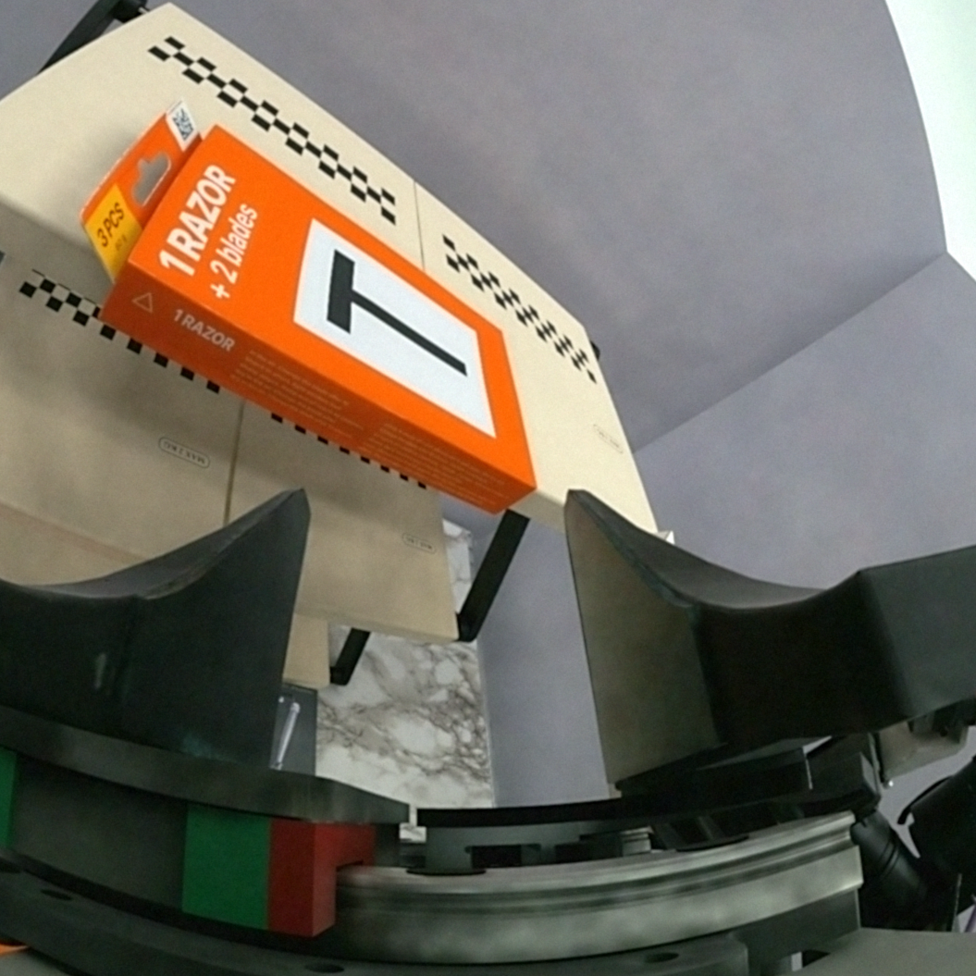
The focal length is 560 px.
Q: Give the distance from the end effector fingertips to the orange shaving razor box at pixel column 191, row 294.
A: 8.4 centimetres
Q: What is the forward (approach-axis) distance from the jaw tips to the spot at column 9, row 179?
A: 6.0 centimetres
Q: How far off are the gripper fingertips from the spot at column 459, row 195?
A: 44.9 centimetres
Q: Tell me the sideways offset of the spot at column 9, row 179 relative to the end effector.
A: left: 13.5 centimetres
